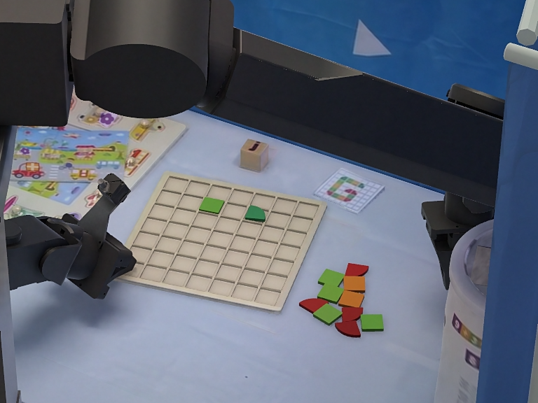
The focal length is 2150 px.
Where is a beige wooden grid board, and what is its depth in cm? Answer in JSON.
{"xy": [179, 259], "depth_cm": 264.1}
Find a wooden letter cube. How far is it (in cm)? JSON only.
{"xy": [249, 150], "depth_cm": 277.5}
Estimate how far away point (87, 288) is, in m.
2.529
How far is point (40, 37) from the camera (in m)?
1.938
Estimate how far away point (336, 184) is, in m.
2.765
